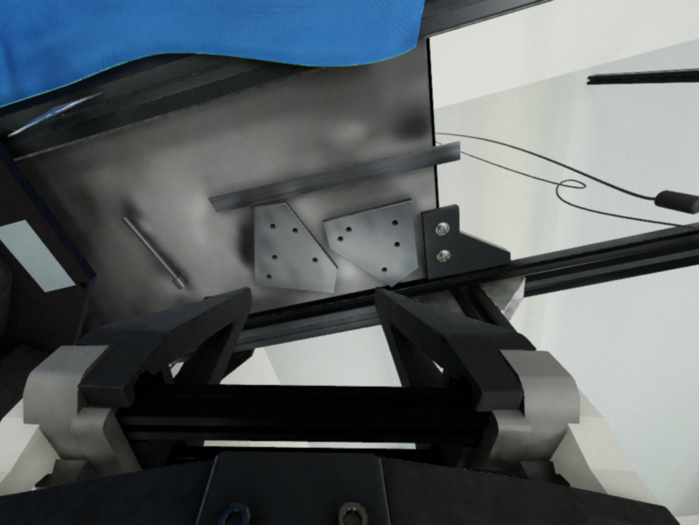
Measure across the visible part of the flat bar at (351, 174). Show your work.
Real size ≈ 15.7 cm
Opposite edges: (212, 205), (460, 150)
Size in pixels = √((460 - 212)² + (205 - 150)²) = 254 px
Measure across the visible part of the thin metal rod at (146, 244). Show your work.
Real size ≈ 6.0 cm
Opposite edges: (123, 218), (184, 286)
Size in pixels = √((184 - 123)² + (286 - 218)²) = 91 px
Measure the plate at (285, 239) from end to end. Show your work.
Real size ≈ 4.7 cm
Opposite edges: (254, 247), (322, 247)
Size in pixels = 322 - 254 = 68 px
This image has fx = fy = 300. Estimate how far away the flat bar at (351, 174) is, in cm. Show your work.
Depth = focal length × real size / size in pixels = 300 × 15.7 / 254 = 18.5 cm
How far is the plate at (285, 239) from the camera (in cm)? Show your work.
Depth = focal length × real size / size in pixels = 300 × 4.7 / 68 = 20.7 cm
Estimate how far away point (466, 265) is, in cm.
21.9
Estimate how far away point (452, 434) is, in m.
0.08
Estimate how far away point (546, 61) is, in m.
0.78
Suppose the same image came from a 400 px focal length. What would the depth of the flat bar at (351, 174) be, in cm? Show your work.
Depth = focal length × real size / size in pixels = 400 × 15.7 / 254 = 24.7 cm
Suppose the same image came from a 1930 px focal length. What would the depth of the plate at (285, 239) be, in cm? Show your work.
Depth = focal length × real size / size in pixels = 1930 × 4.7 / 68 = 133.4 cm
